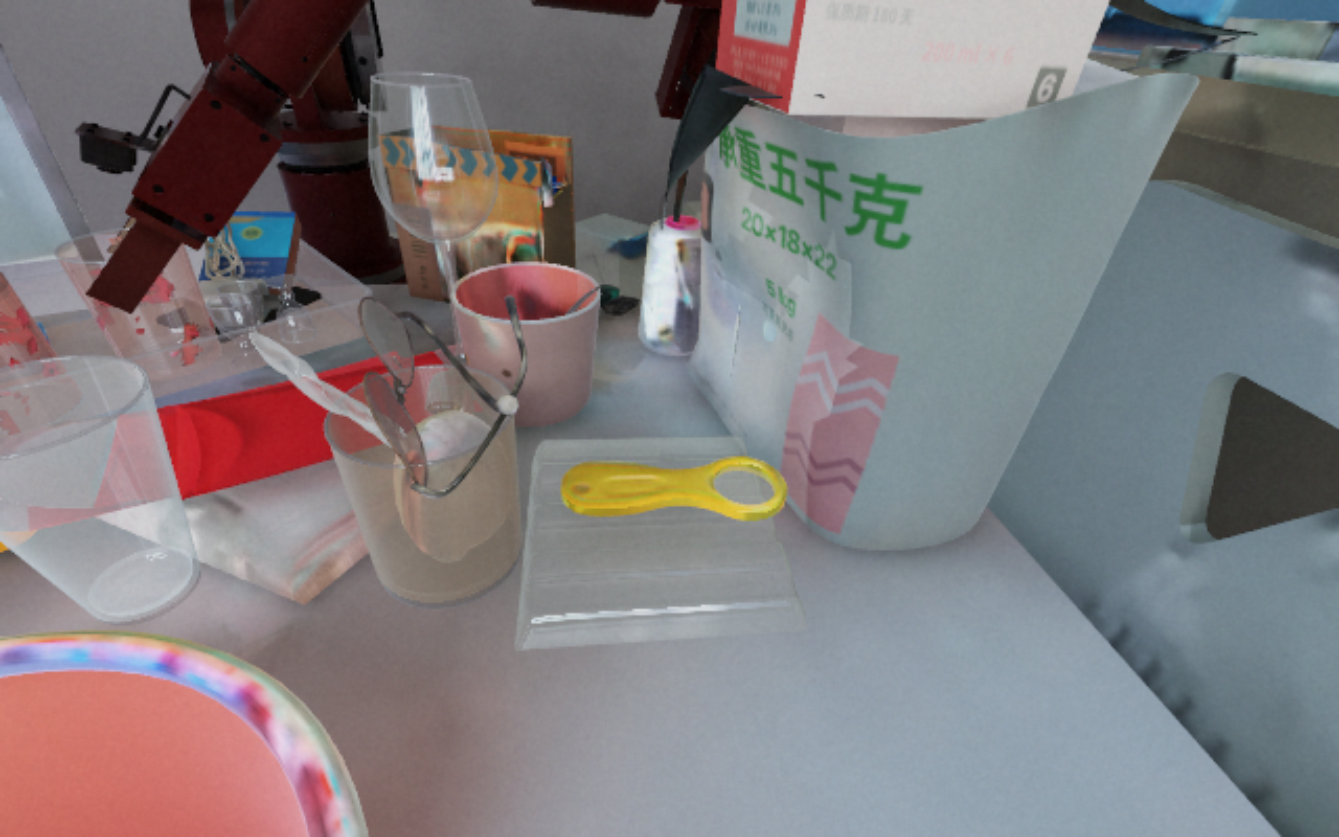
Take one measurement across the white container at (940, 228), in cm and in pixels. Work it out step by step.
Physical span ≈ 21.4 cm
Opposite edges: (694, 88), (1084, 311)
Apparent span = √((1084 − 694)² + (311 − 88)²) = 449 px
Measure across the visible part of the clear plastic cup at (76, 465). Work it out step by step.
Physical span ≈ 12.1 cm
Opposite edges: (47, 357), (120, 625)
Apparent span = √((120 − 47)² + (625 − 357)²) = 278 px
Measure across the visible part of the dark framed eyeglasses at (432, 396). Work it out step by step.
Physical span ≈ 5.9 cm
Opposite edges: (366, 398), (516, 395)
Apparent span = √((516 − 366)² + (398 − 395)²) = 150 px
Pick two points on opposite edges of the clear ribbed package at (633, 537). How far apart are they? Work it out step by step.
Physical span ≈ 13.5 cm
Opposite edges: (525, 545), (773, 528)
Apparent span = √((773 − 525)² + (545 − 528)²) = 249 px
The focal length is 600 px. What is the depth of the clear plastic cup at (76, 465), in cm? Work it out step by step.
Distance = focal length × physical span / apparent span = 600 × 12.1 / 278 = 26.1 cm
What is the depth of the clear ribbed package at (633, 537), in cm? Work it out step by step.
Distance = focal length × physical span / apparent span = 600 × 13.5 / 249 = 32.5 cm
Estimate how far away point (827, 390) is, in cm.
31.2
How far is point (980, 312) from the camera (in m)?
0.270
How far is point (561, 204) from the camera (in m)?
0.544
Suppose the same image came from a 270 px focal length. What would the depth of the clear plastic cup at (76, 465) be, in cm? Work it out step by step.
Distance = focal length × physical span / apparent span = 270 × 12.1 / 278 = 11.8 cm
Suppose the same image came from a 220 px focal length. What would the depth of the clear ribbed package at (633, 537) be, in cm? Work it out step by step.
Distance = focal length × physical span / apparent span = 220 × 13.5 / 249 = 11.9 cm
